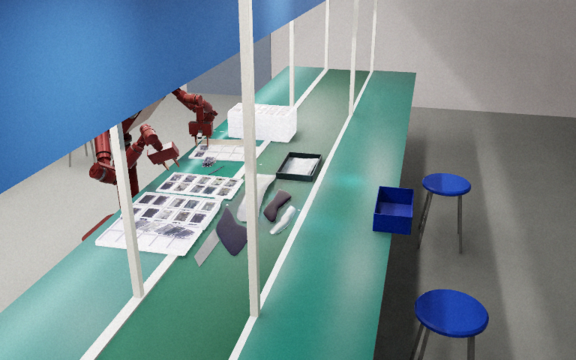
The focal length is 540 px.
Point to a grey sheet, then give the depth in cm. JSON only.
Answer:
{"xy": [207, 247], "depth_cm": 234.5}

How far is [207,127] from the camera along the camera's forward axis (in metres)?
3.295

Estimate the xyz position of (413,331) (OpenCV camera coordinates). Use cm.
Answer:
(68.4, 82.7, 296.0)

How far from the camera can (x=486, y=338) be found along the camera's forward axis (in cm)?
290.9

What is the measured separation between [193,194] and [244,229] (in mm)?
455

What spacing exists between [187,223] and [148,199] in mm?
337

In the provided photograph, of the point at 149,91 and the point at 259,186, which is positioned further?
the point at 259,186

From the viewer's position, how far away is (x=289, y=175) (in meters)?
2.978

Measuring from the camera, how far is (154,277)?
213.0cm

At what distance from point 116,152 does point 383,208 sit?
136.8 centimetres

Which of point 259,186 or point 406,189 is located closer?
point 406,189

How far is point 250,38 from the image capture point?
151.2 cm

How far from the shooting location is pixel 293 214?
2612 mm

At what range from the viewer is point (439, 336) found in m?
2.926

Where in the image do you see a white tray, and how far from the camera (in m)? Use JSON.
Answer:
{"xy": [233, 150], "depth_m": 3.360}

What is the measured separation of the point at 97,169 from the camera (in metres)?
2.545

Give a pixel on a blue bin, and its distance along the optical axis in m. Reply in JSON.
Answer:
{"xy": [394, 201], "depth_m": 2.697}

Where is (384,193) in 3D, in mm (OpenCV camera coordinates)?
(477, 65, 2691)

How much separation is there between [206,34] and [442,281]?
2.289 metres

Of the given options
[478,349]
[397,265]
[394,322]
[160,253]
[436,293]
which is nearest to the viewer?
[160,253]

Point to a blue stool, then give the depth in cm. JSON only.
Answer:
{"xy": [457, 188], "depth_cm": 355.5}
